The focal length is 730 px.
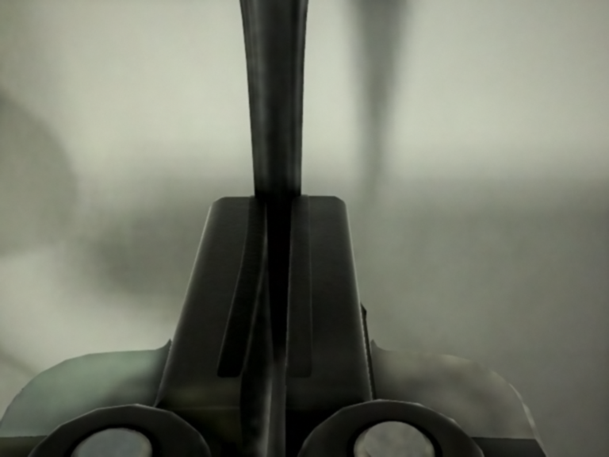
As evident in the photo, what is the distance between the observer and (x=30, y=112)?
166mm

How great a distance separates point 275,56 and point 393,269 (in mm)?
119

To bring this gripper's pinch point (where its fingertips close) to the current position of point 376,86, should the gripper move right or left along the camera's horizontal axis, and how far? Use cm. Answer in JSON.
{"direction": "right", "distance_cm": 1.9}

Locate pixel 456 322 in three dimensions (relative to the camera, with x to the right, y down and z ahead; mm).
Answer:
(41, 25, 194)

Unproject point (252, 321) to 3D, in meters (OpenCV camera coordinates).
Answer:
(-0.004, 0.008, 0.061)

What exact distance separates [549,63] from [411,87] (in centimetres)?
3.1

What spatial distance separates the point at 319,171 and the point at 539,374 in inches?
3.44

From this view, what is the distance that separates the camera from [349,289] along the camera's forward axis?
6.5 cm

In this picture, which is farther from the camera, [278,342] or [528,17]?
[528,17]

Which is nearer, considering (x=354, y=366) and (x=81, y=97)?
(x=354, y=366)

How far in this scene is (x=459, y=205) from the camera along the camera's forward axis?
0.178 metres

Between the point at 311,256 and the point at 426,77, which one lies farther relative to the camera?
the point at 426,77

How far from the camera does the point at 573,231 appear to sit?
7.14 inches

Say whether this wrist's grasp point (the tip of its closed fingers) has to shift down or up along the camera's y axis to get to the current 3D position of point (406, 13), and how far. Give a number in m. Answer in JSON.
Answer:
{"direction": "up", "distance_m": 0.051}

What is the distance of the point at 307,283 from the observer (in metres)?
0.065

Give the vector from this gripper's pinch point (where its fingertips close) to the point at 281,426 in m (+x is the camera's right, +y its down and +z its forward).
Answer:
(0.000, 0.021, 0.005)

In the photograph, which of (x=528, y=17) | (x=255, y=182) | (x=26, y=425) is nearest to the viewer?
(x=26, y=425)

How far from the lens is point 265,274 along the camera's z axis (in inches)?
2.90

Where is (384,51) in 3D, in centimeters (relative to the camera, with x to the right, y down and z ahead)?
(1.8, -3.9, 16.0)

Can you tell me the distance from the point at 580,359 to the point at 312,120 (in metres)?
0.101

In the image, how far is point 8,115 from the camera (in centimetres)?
16.6

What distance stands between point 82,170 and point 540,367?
0.133 metres

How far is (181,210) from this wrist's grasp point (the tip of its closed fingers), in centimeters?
9.3

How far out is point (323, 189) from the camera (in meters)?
0.176

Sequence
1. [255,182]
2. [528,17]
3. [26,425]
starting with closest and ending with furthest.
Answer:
[26,425], [255,182], [528,17]

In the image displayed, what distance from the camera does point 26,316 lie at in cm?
19.2

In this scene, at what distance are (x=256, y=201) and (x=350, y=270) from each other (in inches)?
0.68
